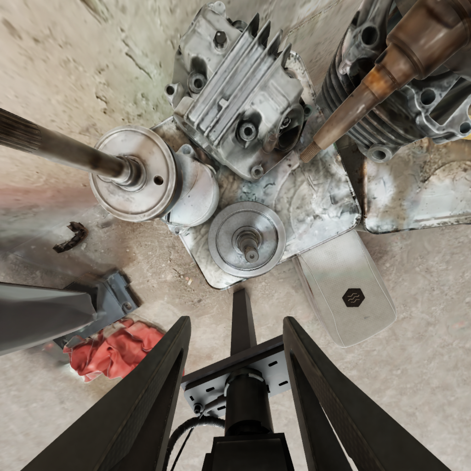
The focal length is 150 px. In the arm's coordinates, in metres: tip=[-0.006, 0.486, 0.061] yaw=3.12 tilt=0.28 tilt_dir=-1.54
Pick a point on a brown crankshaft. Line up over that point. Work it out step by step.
Brown crankshaft: at (443, 30)
Spot straight below the gripper: (237, 262)
Error right in the image ≈ 0.103 m
Error up in the image ≈ 0.162 m
Image right, in the arm's axes = (cos(yaw), sin(yaw)) = (cos(3.12), sin(3.12)) = (-1.000, 0.022)
Image up, in the arm's axes = (-sin(yaw), cos(yaw)) = (-0.022, -1.000)
Move = error right · image right + error up · image up = 0.103 · (-1.000, 0.022) + 0.162 · (-0.022, -1.000) = (-0.107, -0.160) m
New position = tip + move = (-0.006, 0.486) + (-0.107, -0.160) = (-0.113, 0.326) m
Distance to move = √((-0.107)² + (-0.160)²) = 0.192 m
Lined up before the move (within 0.02 m)? 0.192 ≥ 0.02, so no
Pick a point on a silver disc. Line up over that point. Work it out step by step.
Silver disc: at (139, 165)
Spot straight below the gripper: (237, 262)
Error right in the image ≈ -0.102 m
Error up in the image ≈ 0.112 m
Image right, in the arm's axes = (cos(yaw), sin(yaw)) = (cos(3.12), sin(3.12)) = (-1.000, 0.022)
Image up, in the arm's axes = (-sin(yaw), cos(yaw)) = (-0.022, -1.000)
Move = error right · image right + error up · image up = -0.102 · (-1.000, 0.022) + 0.112 · (-0.022, -1.000) = (0.100, -0.114) m
New position = tip + move = (-0.006, 0.486) + (0.100, -0.114) = (0.094, 0.372) m
Distance to move = √(0.100² + (-0.114)²) = 0.152 m
Lined up before the move (within 0.02 m)? 0.152 ≥ 0.02, so no
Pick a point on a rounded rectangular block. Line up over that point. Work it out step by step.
Rounded rectangular block: at (353, 301)
Spot straight below the gripper: (237, 262)
Error right in the image ≈ 0.303 m
Error up in the image ≈ -0.152 m
Image right, in the arm's axes = (cos(yaw), sin(yaw)) = (cos(3.12), sin(3.12)) = (-1.000, 0.022)
Image up, in the arm's axes = (-sin(yaw), cos(yaw)) = (-0.022, -1.000)
Move = error right · image right + error up · image up = 0.303 · (-1.000, 0.022) + (-0.152) · (-0.022, -1.000) = (-0.300, 0.159) m
New position = tip + move = (-0.006, 0.486) + (-0.300, 0.159) = (-0.306, 0.645) m
Distance to move = √((-0.300)² + 0.159²) = 0.340 m
Lined up before the move (within 0.02 m)? 0.340 ≥ 0.02, so no
